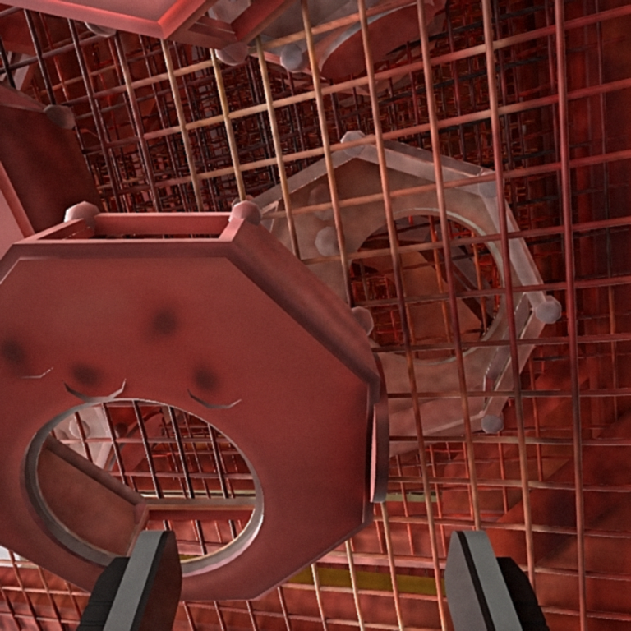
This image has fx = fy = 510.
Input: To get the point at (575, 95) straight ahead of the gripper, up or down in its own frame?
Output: up
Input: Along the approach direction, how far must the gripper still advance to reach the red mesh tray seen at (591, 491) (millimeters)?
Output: 61 millimetres
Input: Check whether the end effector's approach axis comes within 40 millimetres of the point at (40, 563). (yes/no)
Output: no
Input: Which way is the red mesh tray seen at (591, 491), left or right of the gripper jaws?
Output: right
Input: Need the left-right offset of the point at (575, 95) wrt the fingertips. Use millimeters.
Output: 64 millimetres to the right
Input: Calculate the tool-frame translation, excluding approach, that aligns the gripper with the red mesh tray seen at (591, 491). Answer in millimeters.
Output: 106 millimetres to the right, 43 millimetres down
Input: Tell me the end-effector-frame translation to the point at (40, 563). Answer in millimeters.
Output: 80 millimetres to the left, 26 millimetres down, 17 millimetres forward
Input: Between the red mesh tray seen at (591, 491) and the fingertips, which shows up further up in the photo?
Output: the red mesh tray seen at (591, 491)
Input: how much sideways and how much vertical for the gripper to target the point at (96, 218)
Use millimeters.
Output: 59 millimetres to the left, 66 millimetres up
